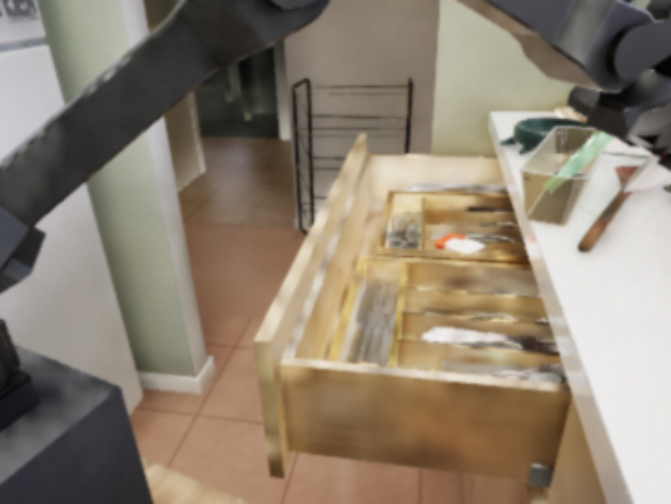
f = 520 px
Q: Compare the brown cooking spoon at 622,198 with the surface at 566,386: which one is closer to the camera?
A: surface at 566,386
Q: Compare the surface at 199,382 with the silverware knife at 363,329: which one is closer to the camera?
A: silverware knife at 363,329
Q: Compare the surface at 425,420 with the surface at 206,304: which one is closer to the camera?
A: surface at 425,420
Q: Compare the surface at 139,28 with the surface at 602,106: which one is closer to the camera?
A: surface at 602,106
Q: Find the depth of the surface at 354,15. Use mm. Number only.
A: 2302
Q: what is distance between the brown cooking spoon at 622,198 and the silverware knife at 363,329
Use mm. Number only.
A: 373
